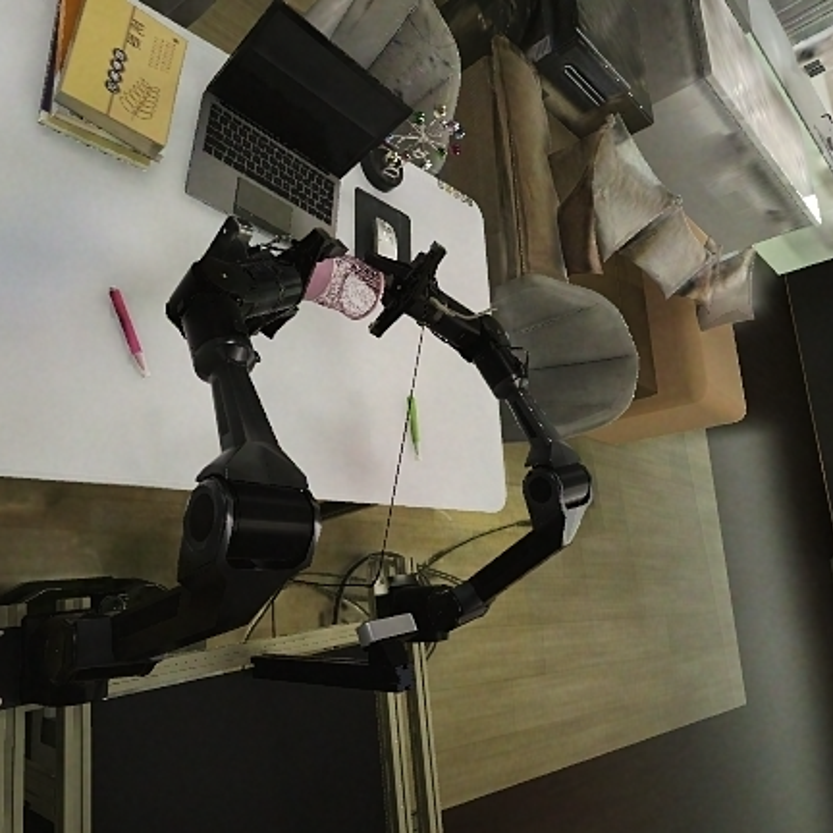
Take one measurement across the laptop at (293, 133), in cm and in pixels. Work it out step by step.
Actual size ≈ 28.8 cm
Endpoints: (210, 82), (350, 169)
Size in the image = √((350 − 210)² + (169 − 82)²) = 165 px
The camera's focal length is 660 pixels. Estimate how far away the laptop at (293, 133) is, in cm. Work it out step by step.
Depth = focal length × actual size / size in the image = 660 × 28.8 / 165 = 115.2 cm
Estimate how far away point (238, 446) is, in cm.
52.8
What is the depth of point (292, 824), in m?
0.974
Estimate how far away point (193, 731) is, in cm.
89.9
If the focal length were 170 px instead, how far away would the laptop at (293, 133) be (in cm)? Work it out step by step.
Depth = focal length × actual size / size in the image = 170 × 28.8 / 165 = 29.7 cm
